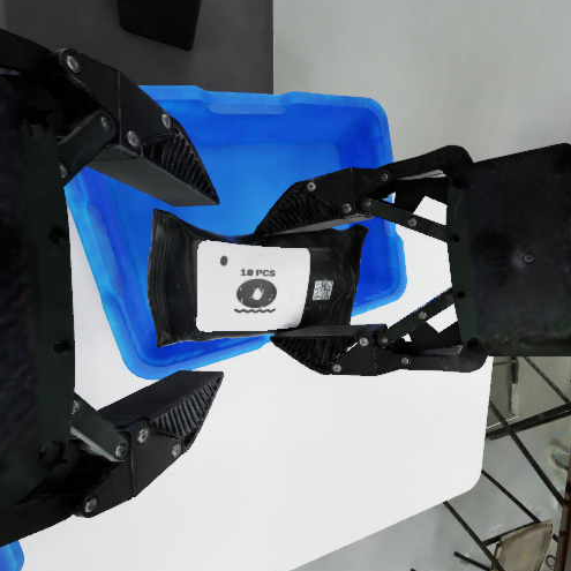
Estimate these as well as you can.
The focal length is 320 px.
**Along the camera's viewing axis, how much farther is the point at 128,535 than the point at 29,446? No need to be exact.**
31 centimeters

**Distance of the black packet at 282,273 relative to the point at 380,485? No need to be exact.**
49 centimeters

**What's nearer the camera in this picture, the black packet at 282,273 or the point at 253,569?**
The black packet at 282,273

